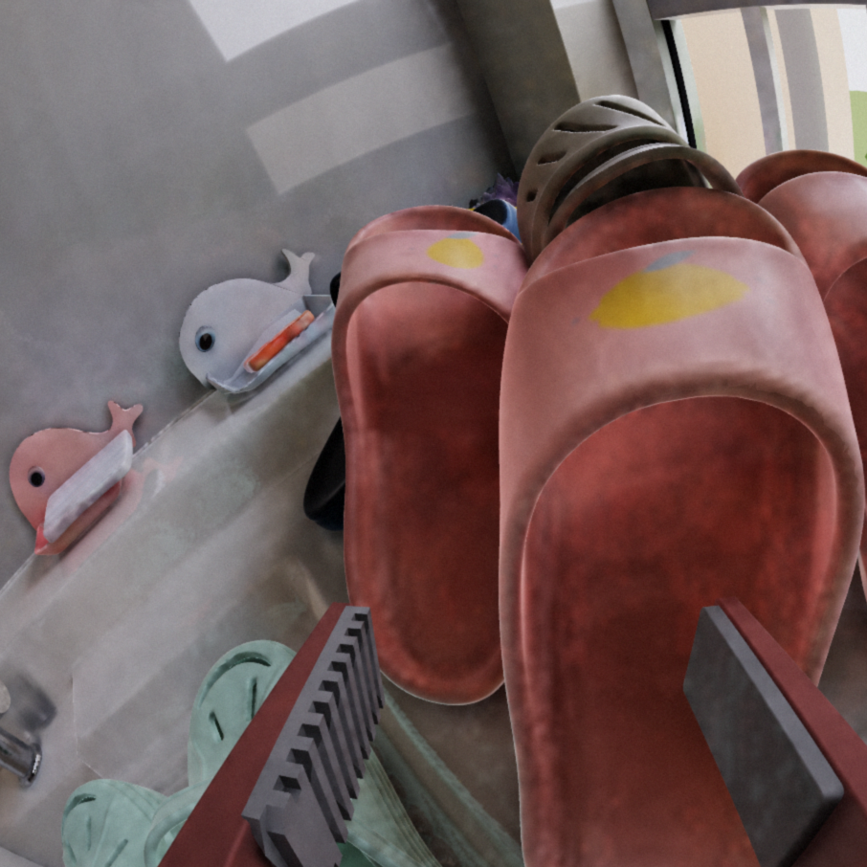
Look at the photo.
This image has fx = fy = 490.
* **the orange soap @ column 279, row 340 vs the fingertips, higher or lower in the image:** Higher
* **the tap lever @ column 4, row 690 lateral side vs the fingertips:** Left
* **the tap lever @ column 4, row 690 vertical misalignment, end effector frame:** 17.1 cm down
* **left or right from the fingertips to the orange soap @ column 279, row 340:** Left
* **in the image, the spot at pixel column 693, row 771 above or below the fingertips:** Below
